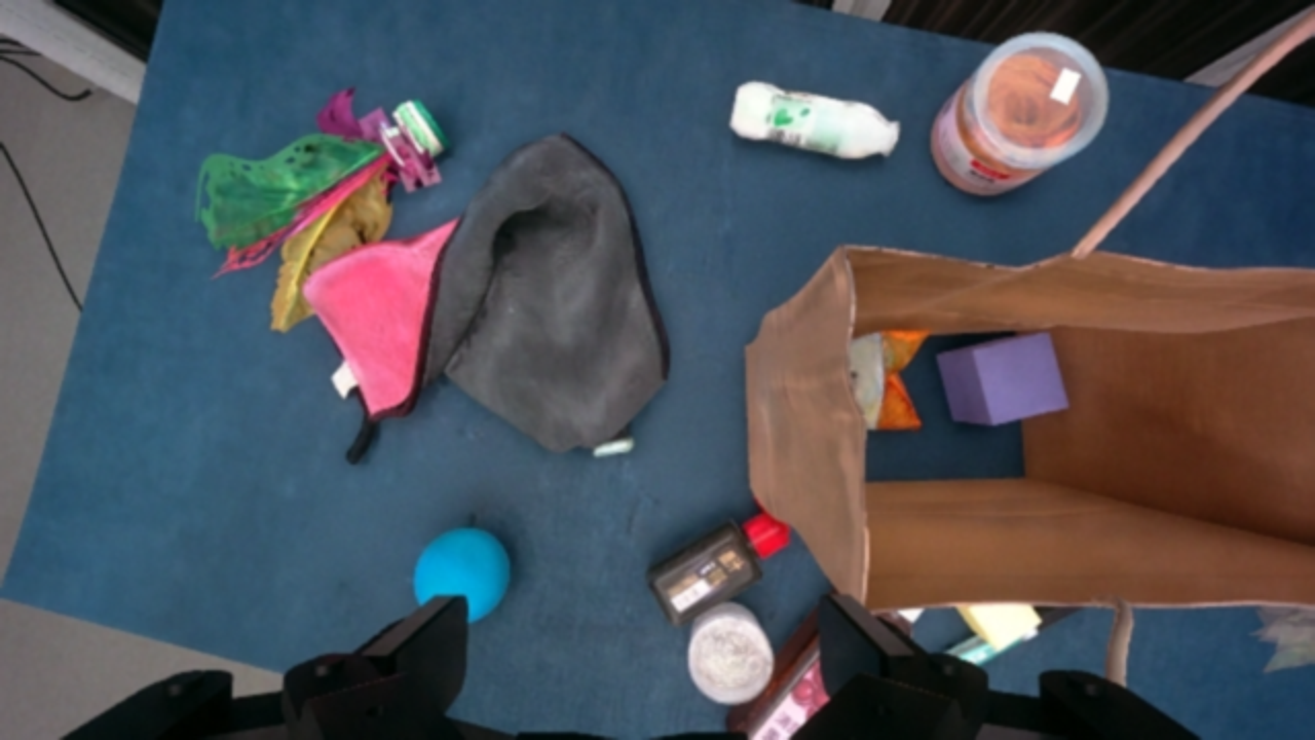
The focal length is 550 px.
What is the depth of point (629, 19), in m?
0.425
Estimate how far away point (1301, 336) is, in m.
0.215
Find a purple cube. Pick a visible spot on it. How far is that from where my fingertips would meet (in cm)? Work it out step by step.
Where the fingertips would meet: at (644, 627), depth ≈ 13.9 cm
Purple cube: at (993, 366), depth ≈ 35.1 cm
Forward = object depth - fingertip depth = 35.1 - 13.9 = 21.2 cm
Right of the fingertips ≈ 21.7 cm
Down from the fingertips ≈ -6.7 cm
Straight-line distance = sqrt(forward^2 + right^2 + down^2) = sqrt(21.2^2 + 21.7^2 + (-6.7)^2) = 31.1 cm
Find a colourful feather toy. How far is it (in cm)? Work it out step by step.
Pixel: (323, 179)
Edge pixels: (226, 271), (383, 113)
Apparent span = sqrt((383 - 226)^2 + (271 - 113)^2) = 223 px
Actual span ≈ 16.2 cm
Distance = focal length * actual span / apparent span = 550 * 16.2 / 223 = 40.0 cm
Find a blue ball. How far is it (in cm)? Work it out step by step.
Pixel: (459, 562)
Edge pixels: (421, 555), (506, 587)
Apparent span = sqrt((506 - 421)^2 + (587 - 555)^2) = 91 px
Actual span ≈ 6.0 cm
Distance = focal length * actual span / apparent span = 550 * 6.0 / 91 = 36.3 cm
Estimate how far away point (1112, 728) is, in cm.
7.2
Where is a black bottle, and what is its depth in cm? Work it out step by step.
Pixel: (677, 582)
Edge pixels: (655, 600), (752, 543)
Apparent span = sqrt((752 - 655)^2 + (600 - 543)^2) = 113 px
Actual span ≈ 7.7 cm
Distance = focal length * actual span / apparent span = 550 * 7.7 / 113 = 37.5 cm
